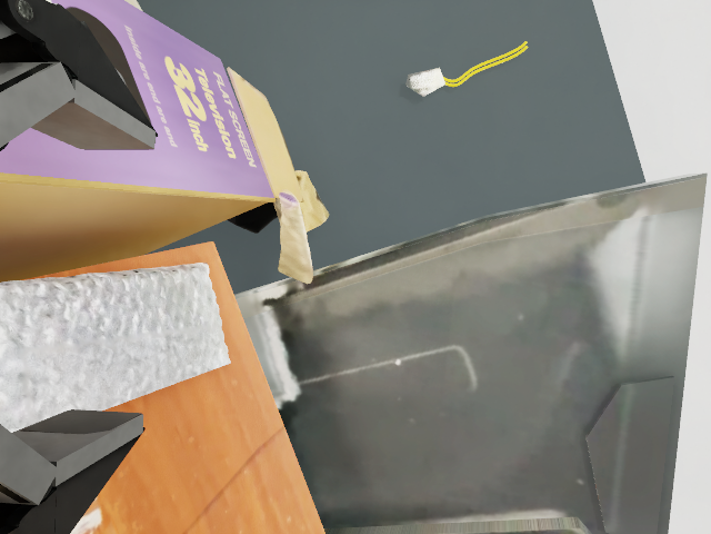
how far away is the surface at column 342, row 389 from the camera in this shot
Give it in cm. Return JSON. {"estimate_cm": 39.9}
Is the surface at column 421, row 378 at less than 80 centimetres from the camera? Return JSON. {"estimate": true}
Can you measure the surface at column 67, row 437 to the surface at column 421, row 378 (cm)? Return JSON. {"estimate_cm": 29.7}
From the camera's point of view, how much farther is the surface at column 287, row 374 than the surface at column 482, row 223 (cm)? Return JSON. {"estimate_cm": 8.7}
